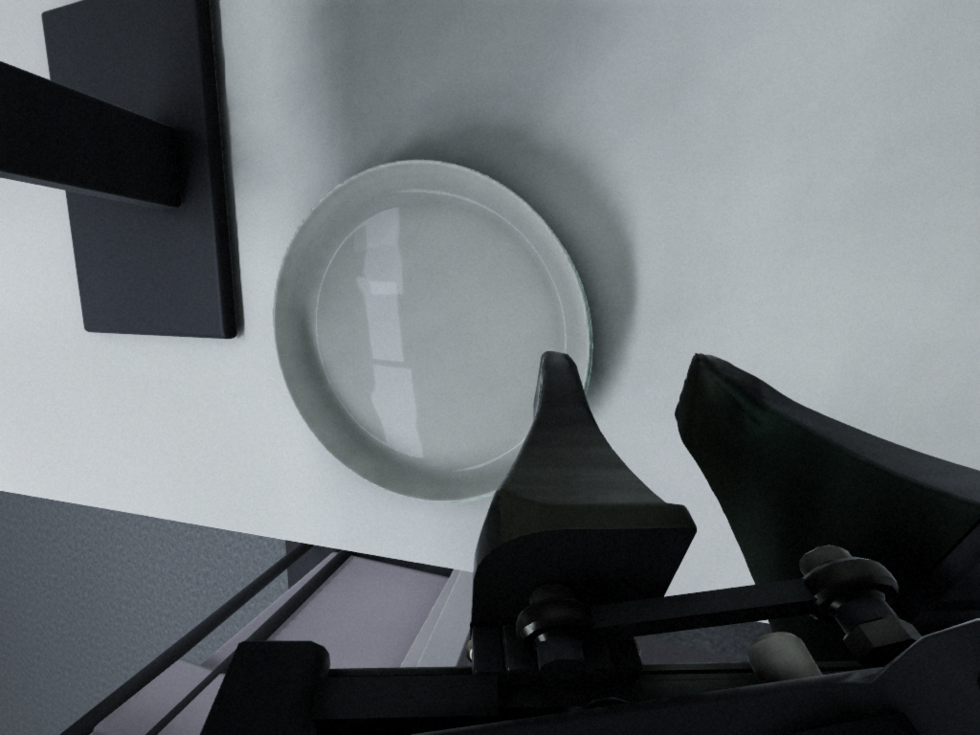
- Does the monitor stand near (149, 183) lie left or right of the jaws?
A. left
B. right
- A
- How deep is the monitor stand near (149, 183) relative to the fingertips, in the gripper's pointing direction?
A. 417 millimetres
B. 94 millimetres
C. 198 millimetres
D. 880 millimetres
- C
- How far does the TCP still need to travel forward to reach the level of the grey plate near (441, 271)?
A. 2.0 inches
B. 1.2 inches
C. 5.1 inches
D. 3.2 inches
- C
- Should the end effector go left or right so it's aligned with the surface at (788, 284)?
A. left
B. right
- B
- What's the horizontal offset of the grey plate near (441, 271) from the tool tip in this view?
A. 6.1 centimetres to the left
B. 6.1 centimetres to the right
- A
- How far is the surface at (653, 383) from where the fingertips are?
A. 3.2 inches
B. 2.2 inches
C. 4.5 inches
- C
